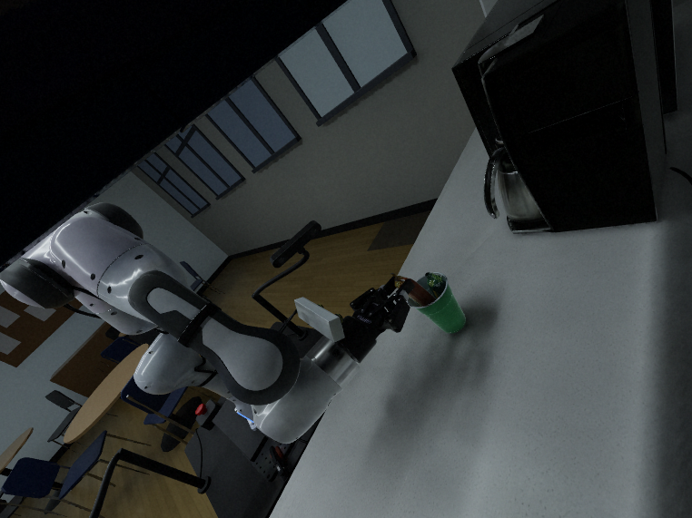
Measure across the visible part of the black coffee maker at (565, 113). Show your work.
True span ≈ 29.7 cm
Edges: (494, 121), (661, 103)
Span in the image = √((661 - 494)² + (121 - 103)²) = 168 px
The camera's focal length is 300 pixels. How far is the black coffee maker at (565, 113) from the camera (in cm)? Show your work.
Depth = focal length × true span / span in the image = 300 × 29.7 / 168 = 53.0 cm
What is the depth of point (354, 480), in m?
0.569
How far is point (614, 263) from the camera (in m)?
0.538
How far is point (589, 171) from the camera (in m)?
0.529
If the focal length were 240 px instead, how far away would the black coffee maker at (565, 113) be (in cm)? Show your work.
Depth = focal length × true span / span in the image = 240 × 29.7 / 168 = 42.4 cm
